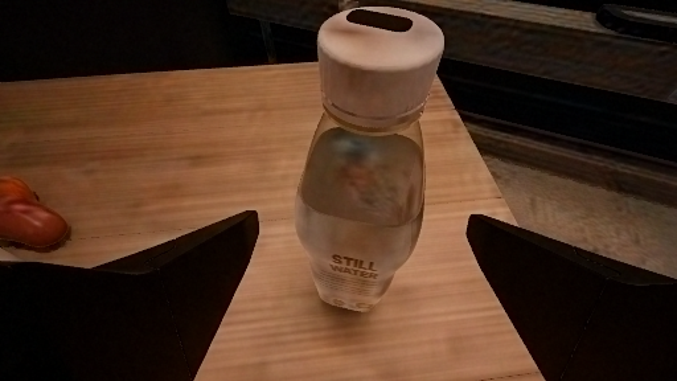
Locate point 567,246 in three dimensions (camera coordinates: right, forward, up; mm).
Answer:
(63, 71, -15)

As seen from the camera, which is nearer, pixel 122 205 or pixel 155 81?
pixel 122 205

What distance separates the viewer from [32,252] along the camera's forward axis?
0.836 ft

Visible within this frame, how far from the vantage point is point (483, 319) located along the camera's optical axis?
218 millimetres

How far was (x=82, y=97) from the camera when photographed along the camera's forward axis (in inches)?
15.42

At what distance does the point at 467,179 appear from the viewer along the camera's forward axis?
301 millimetres

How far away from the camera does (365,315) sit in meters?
0.221

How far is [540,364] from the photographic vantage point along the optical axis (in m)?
0.072

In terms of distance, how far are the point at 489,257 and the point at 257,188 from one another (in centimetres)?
25.3

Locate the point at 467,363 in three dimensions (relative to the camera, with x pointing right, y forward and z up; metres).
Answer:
(0.100, 0.201, -0.134)

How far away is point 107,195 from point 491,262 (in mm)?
373

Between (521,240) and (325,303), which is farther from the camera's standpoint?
(325,303)

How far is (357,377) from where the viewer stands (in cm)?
19.7

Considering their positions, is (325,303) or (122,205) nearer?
(325,303)

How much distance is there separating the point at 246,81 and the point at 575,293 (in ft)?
1.477

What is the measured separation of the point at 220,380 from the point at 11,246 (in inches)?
10.23

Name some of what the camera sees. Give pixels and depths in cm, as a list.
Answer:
- water bottle (356, 237): 9.8 cm
- black elongated slab (651, 27): 50.5 cm

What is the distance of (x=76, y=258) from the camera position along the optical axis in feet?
0.822
